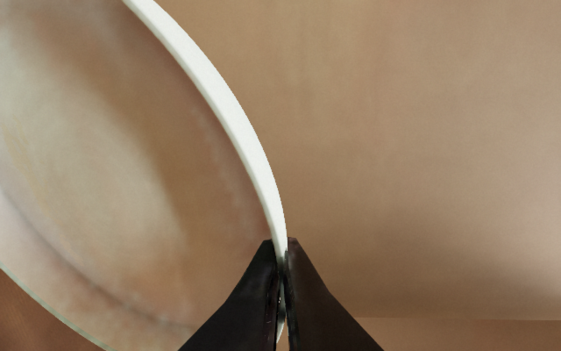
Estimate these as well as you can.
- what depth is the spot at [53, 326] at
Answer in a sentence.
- The depth is 0.270 m.
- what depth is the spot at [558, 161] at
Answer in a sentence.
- The depth is 0.380 m.
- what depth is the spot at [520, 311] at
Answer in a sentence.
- The depth is 0.584 m.
